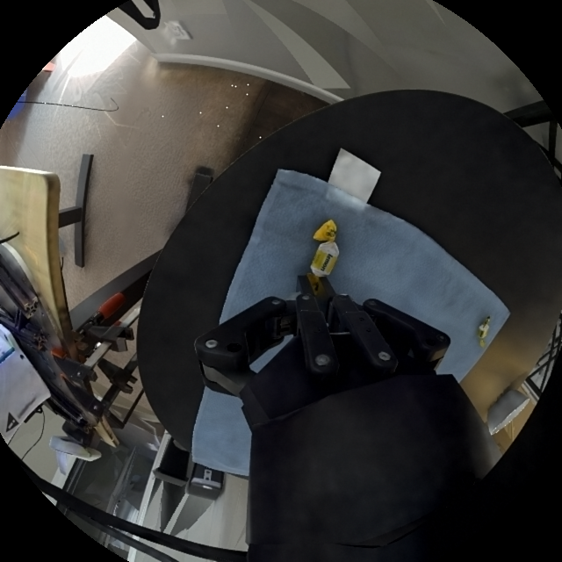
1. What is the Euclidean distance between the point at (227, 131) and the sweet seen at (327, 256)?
around 86.7cm
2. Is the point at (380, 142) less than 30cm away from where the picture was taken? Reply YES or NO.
YES
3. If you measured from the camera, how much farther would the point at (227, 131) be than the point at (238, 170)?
around 58.0cm
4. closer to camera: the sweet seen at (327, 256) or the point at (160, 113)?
the sweet seen at (327, 256)
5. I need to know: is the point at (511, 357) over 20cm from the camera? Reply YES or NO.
YES
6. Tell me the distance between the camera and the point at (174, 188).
around 83.1cm
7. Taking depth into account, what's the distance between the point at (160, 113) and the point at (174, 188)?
around 37.9cm
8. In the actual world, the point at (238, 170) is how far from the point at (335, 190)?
around 7.6cm
